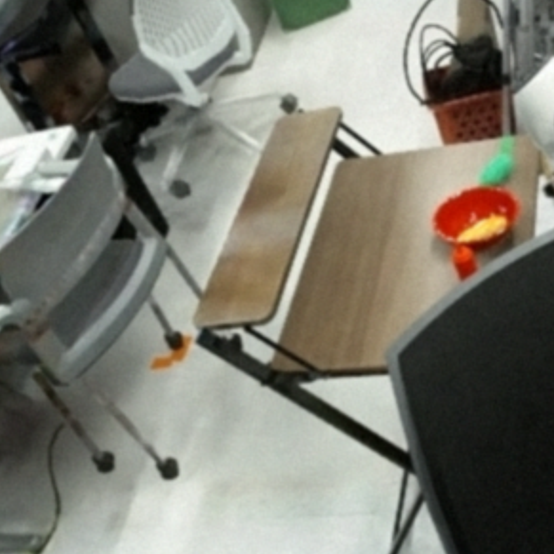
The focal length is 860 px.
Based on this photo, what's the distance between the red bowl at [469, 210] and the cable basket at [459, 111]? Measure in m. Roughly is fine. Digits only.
1.4
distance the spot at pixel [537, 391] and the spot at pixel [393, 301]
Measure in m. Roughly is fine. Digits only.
0.6
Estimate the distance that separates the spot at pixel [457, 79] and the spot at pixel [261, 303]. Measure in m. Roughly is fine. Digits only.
1.7
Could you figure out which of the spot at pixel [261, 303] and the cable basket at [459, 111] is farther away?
cable basket at [459, 111]
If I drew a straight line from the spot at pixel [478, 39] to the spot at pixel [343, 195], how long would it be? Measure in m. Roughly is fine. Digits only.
1.4
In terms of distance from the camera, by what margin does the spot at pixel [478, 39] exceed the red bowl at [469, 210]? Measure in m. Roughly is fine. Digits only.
1.3
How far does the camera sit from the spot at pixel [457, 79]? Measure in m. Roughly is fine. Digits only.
2.9
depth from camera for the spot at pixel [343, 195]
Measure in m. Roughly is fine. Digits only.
1.8
